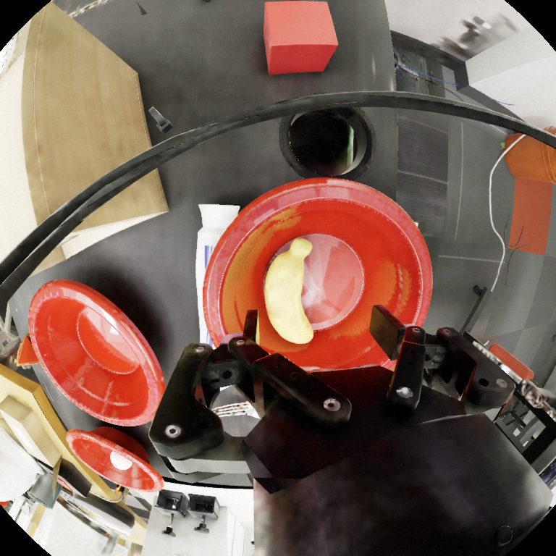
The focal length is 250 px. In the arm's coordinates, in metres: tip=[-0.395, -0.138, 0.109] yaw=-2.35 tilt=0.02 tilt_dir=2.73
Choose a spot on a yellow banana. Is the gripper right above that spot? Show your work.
Yellow banana: at (287, 292)
Where the gripper would land: (304, 289)
Error right in the picture ≈ -0.018 m
Error up in the picture ≈ 0.009 m
Picture right, in the arm's axes = (cos(yaw), sin(yaw)) = (cos(-2.35), sin(-2.35)) = (-0.703, -0.711)
Picture up, in the arm's axes = (-sin(yaw), cos(yaw)) = (0.711, -0.703)
Move = error right · picture right + error up · picture up = -0.018 · (-0.703, -0.711) + 0.009 · (0.711, -0.703) = (0.019, 0.006) m
Target = tip + move = (-0.395, -0.138) + (0.019, 0.006) = (-0.376, -0.132) m
Length of the move = √(0.019² + 0.006²) = 0.01992 m
Lined up (within 0.02 m)? 0.01992 < 0.02, so yes
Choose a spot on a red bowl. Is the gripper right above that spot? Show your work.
Red bowl: at (148, 480)
Where the gripper would land: (304, 289)
Error right in the picture ≈ -0.245 m
Error up in the picture ≈ -0.331 m
Picture right, in the arm's axes = (cos(yaw), sin(yaw)) = (cos(-2.35), sin(-2.35)) = (-0.703, -0.711)
Picture up, in the arm's axes = (-sin(yaw), cos(yaw)) = (0.711, -0.703)
Move = error right · picture right + error up · picture up = -0.245 · (-0.703, -0.711) + (-0.331) · (0.711, -0.703) = (-0.063, 0.407) m
Target = tip + move = (-0.395, -0.138) + (-0.063, 0.407) = (-0.458, 0.269) m
Length of the move = √((-0.063)² + 0.407²) = 0.412 m
Lined up (within 0.02 m)? 0.412 ≥ 0.02, so no
